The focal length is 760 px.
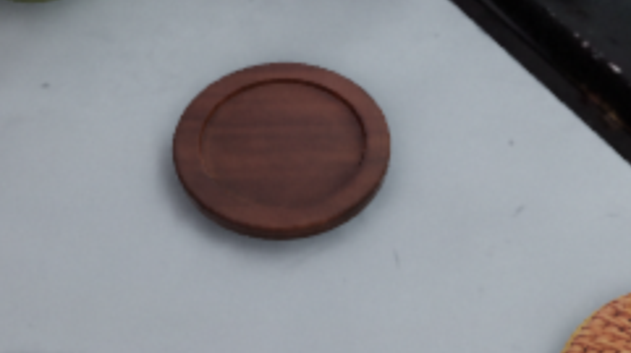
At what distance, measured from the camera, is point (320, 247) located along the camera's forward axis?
0.302 meters

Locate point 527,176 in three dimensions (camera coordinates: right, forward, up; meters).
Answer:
(0.092, 0.320, 0.000)

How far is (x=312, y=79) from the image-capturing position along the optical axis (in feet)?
1.124

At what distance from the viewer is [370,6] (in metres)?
0.384

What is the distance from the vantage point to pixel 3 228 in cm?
31.0

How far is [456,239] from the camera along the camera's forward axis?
0.303 metres

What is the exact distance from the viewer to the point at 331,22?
1.238ft

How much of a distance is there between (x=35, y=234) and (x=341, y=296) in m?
0.123

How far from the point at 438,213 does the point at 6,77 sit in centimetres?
20.3

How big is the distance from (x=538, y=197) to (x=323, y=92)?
105 mm

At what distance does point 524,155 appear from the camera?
0.327 meters

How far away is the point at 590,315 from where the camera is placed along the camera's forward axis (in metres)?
0.281

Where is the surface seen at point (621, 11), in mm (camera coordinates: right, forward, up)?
(157, 376, 84)
